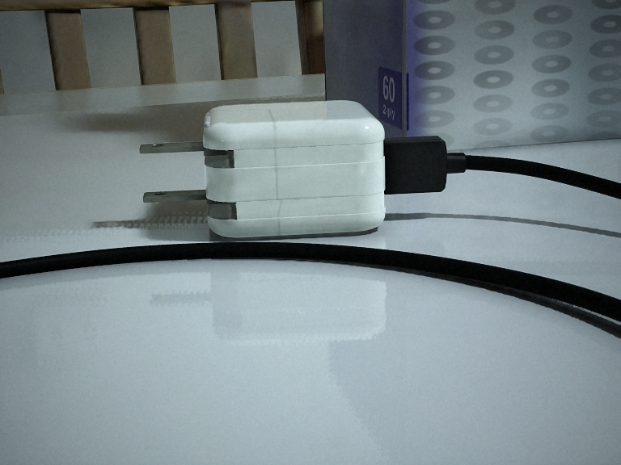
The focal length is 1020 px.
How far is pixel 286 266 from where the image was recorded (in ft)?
0.750

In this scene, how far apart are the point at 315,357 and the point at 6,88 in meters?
1.338

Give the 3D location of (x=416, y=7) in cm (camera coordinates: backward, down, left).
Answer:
(-34.2, -7.5, -3.5)

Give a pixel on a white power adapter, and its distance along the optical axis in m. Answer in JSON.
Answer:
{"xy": [253, 161], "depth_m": 0.245}

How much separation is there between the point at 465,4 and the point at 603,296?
18.0 centimetres

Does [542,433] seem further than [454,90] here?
No

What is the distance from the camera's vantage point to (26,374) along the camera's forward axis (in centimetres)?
17.1

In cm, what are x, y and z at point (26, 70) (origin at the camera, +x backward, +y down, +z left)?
(-142.8, -22.6, 39.6)

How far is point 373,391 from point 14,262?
10.0 centimetres

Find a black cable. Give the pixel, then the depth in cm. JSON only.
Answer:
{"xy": [115, 254], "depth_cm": 23.2}

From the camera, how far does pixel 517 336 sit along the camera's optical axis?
0.600 ft

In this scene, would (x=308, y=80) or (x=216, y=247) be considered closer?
(x=216, y=247)

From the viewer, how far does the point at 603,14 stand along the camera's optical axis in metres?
0.358

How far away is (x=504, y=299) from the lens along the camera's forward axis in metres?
0.203

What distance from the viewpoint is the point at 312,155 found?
0.246 m

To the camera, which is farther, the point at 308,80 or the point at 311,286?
the point at 308,80

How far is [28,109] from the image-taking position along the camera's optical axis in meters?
0.542

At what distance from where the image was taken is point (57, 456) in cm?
14.2

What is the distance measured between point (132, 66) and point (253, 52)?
2.443 feet
